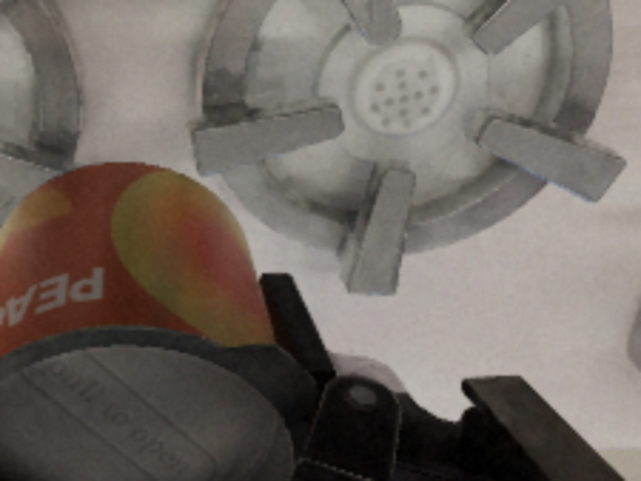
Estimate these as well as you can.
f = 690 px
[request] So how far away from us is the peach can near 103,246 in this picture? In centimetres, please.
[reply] Roughly 12.3 centimetres from the viewpoint.
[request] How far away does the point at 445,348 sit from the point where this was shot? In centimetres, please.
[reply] 31.7 centimetres, roughly.
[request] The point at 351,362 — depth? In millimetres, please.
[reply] Somewhere near 140 millimetres.
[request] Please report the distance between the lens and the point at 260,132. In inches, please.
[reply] I'd say 8.5 inches.
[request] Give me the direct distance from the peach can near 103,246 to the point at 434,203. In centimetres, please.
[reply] Straight line: 16.9 centimetres.
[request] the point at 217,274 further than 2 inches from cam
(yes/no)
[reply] yes
